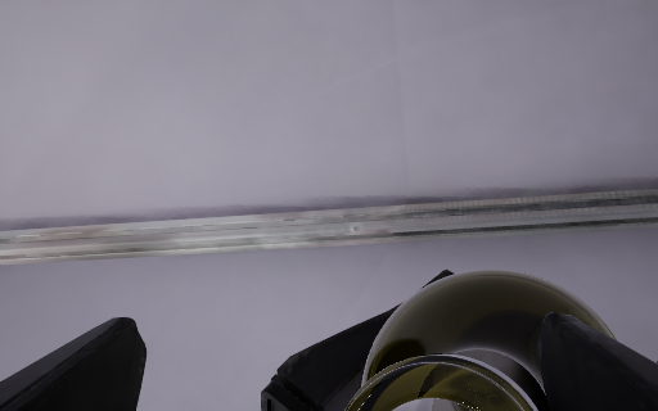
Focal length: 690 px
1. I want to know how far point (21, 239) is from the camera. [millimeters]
Around 778 millimeters
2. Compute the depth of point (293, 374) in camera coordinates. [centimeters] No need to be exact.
Around 24 centimeters
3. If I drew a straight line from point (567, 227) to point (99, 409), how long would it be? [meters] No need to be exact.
Around 0.62 meters
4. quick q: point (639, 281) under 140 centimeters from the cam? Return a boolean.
True
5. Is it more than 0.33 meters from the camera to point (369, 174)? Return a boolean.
True
